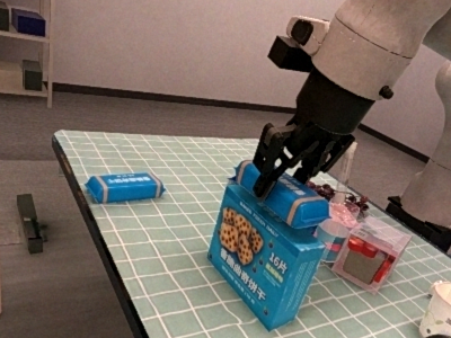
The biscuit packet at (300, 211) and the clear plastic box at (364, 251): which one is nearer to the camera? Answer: biscuit packet
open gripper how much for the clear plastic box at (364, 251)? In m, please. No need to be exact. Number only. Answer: 0.09
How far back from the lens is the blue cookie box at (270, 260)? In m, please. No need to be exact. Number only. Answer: 0.51
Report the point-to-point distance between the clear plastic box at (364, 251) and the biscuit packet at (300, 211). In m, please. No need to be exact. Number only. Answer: 0.25
